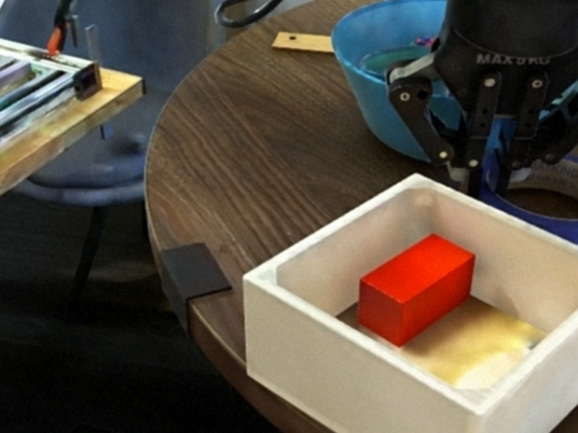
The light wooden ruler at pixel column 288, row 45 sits 807 mm from the camera.
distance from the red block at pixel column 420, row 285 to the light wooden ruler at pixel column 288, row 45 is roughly 376 mm
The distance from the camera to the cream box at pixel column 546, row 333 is 494 mm.
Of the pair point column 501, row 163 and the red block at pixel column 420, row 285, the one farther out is point column 501, row 163.
